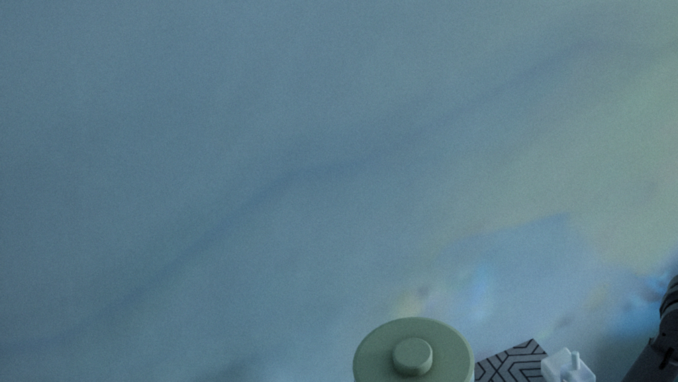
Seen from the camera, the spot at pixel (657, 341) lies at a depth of 153 centimetres.
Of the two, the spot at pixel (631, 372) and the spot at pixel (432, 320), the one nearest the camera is the spot at pixel (631, 372).
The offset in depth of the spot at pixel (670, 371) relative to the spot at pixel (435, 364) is -39 centimetres.
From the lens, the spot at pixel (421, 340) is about 192 centimetres away.
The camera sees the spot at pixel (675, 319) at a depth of 152 centimetres.
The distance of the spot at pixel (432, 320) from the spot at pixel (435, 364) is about 7 centimetres.
